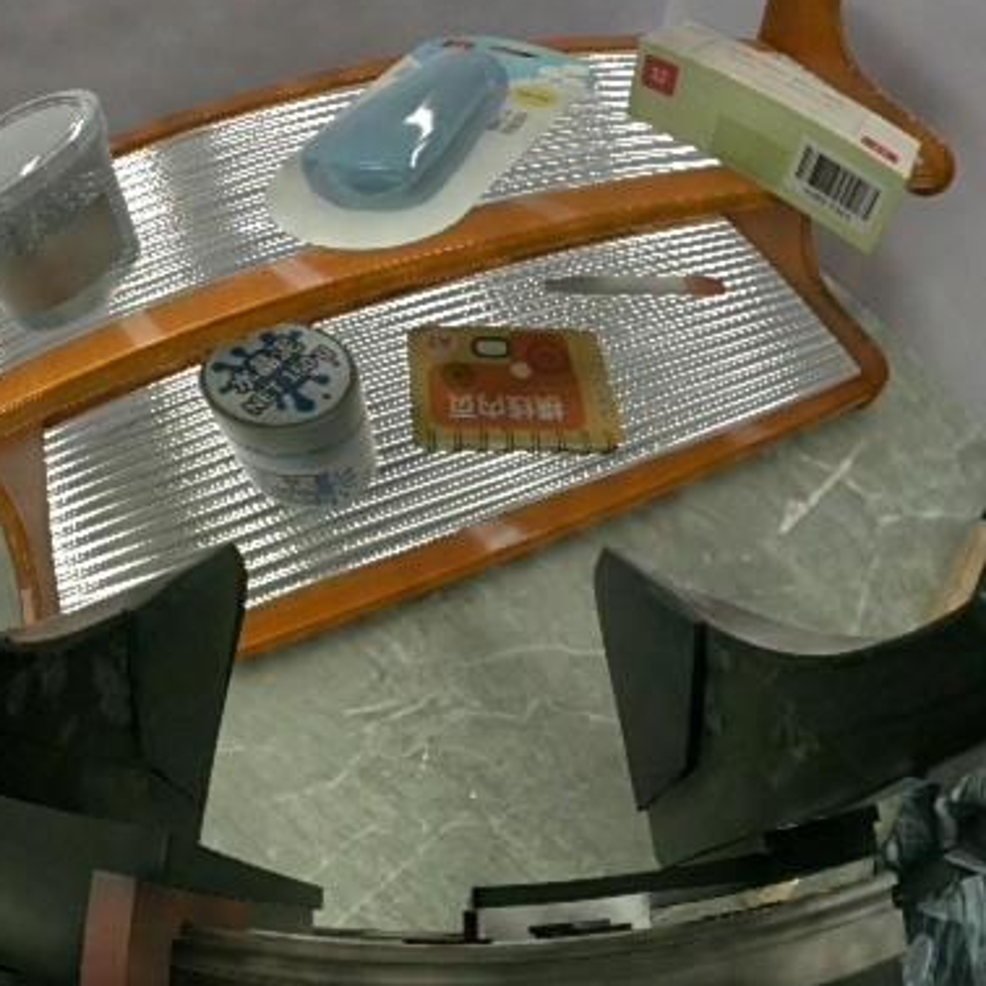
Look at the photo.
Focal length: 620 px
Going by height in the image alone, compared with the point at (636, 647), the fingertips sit higher.
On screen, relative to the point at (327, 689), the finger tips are higher.
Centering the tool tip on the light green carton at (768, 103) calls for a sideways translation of 116 mm to the right.
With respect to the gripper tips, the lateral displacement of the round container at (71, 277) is 96 mm to the left.
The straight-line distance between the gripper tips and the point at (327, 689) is 146 mm.
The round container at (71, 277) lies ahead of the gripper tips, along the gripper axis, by 50 mm.
